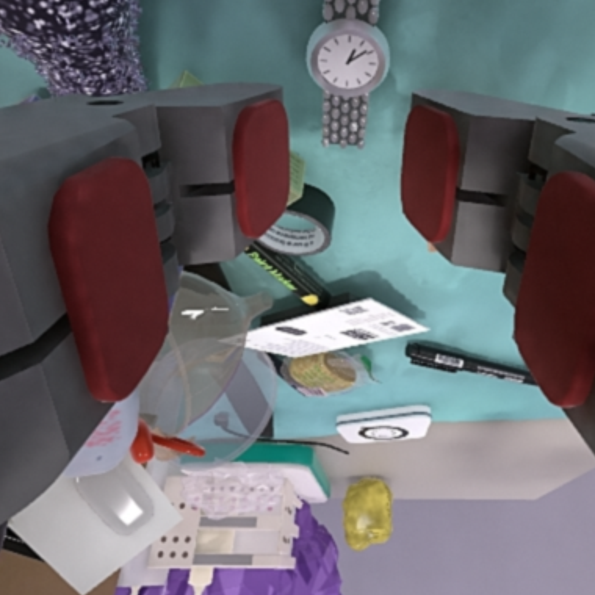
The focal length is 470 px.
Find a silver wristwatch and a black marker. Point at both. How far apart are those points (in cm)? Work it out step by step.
Silver wristwatch: at (345, 41), depth ≈ 14.8 cm
Black marker: at (481, 365), depth ≈ 36.0 cm
Gap across the image ≈ 17.7 cm
Depth gap = 36.0 − 14.8 = 21.2 cm
Straight-line distance = √(gap across the image² + depth gap²) = √(17.7² + 21.2²) = 27.6 cm
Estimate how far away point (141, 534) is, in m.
0.259
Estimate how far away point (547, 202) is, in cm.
6.8
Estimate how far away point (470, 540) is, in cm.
155.6
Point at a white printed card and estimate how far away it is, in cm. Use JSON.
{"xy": [349, 317], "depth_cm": 26.9}
